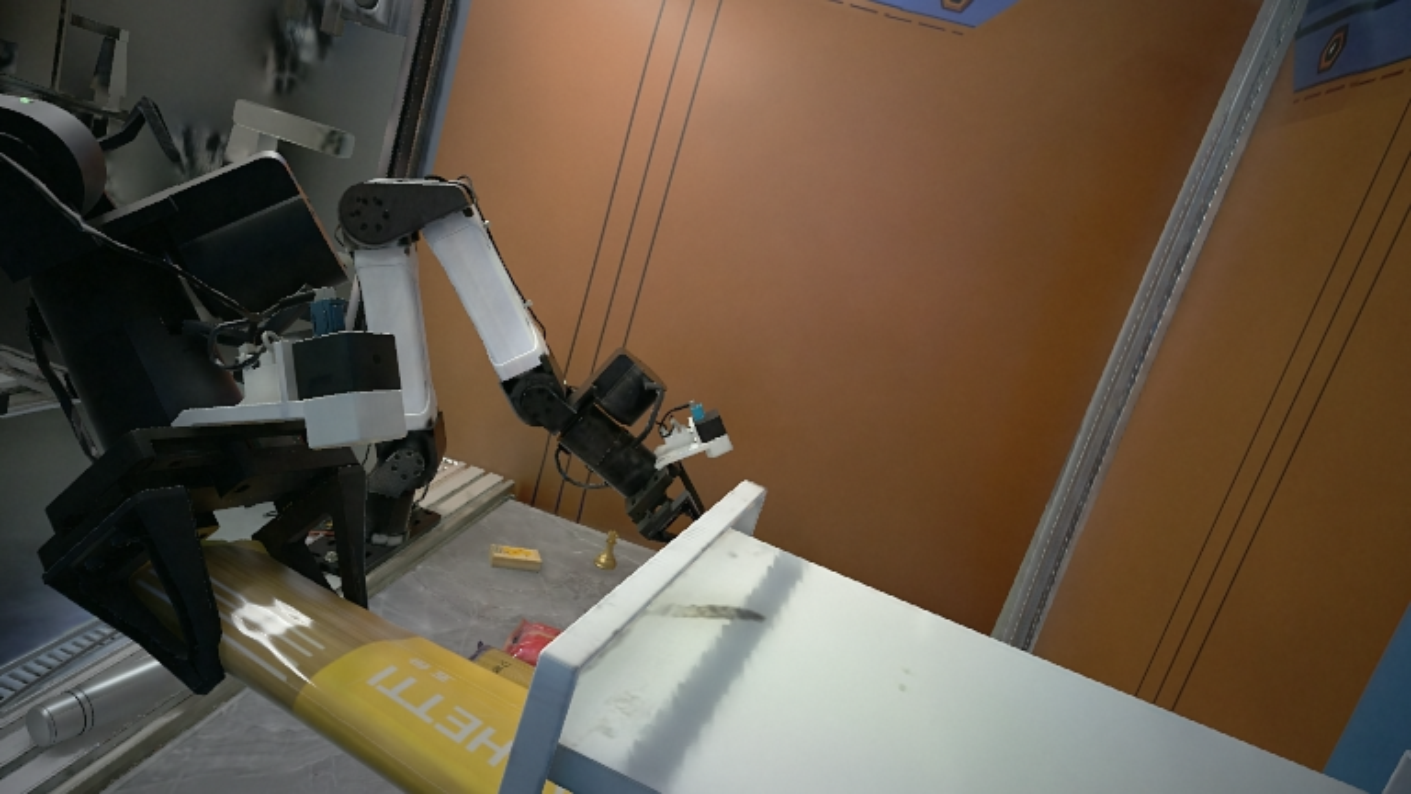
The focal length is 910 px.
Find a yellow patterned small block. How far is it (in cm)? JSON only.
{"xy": [498, 561], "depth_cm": 104.8}
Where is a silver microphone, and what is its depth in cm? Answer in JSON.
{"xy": [107, 688], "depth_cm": 64.4}
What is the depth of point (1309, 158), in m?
0.892
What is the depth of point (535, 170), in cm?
125.0
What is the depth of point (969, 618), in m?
1.246
